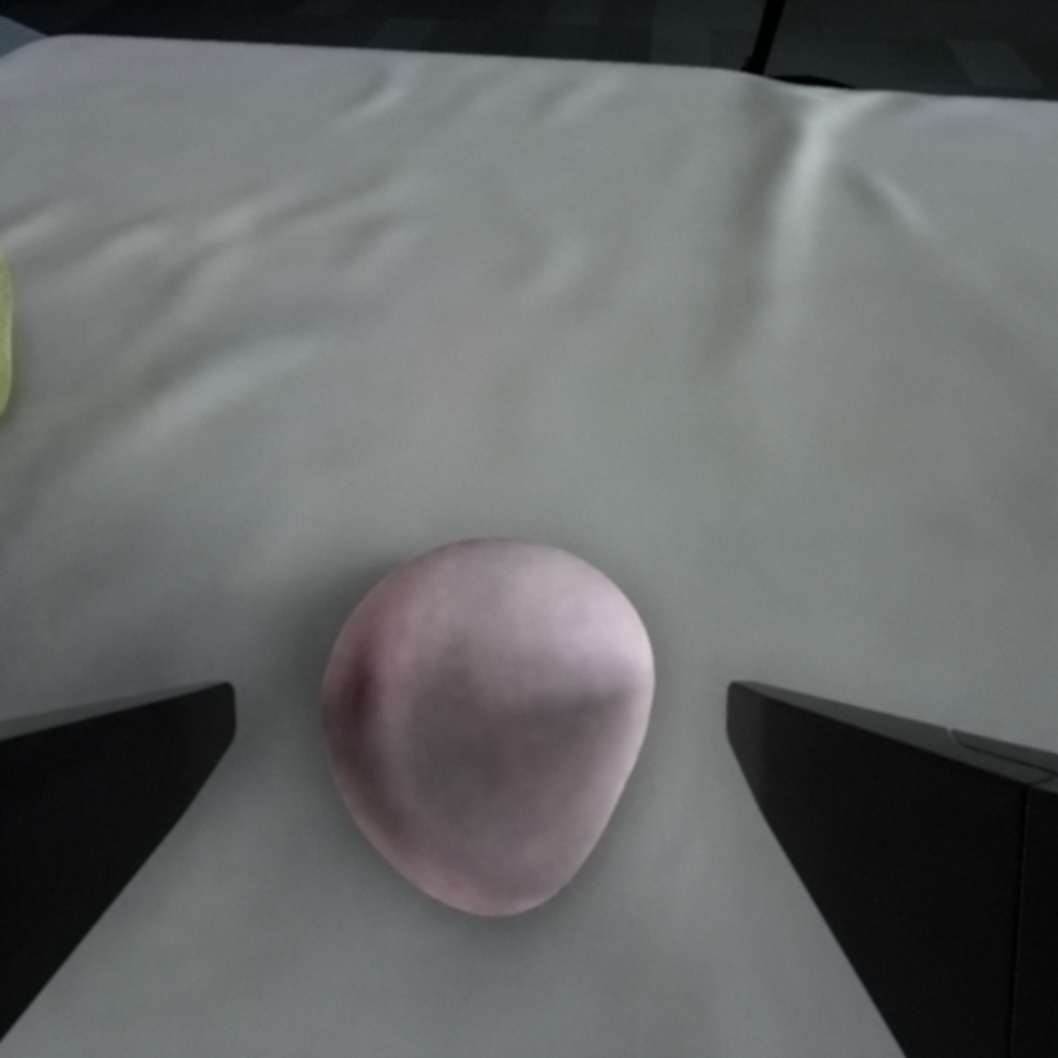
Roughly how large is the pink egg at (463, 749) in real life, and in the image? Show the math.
Real size: about 6.1 cm
Endpoints: (404, 876), (558, 548)
Size in the image = sqrt((558 - 404)^2 + (876 - 548)^2) = 362 px
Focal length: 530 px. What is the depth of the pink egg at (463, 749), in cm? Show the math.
Depth = focal length * real size / size in the image = 530 * 6.1 / 362 = 8.9 cm
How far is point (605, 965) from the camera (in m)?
0.10
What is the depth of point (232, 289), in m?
0.22
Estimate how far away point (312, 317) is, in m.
0.21
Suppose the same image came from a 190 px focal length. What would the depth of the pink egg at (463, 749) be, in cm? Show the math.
Depth = focal length * real size / size in the image = 190 * 6.1 / 362 = 3.2 cm
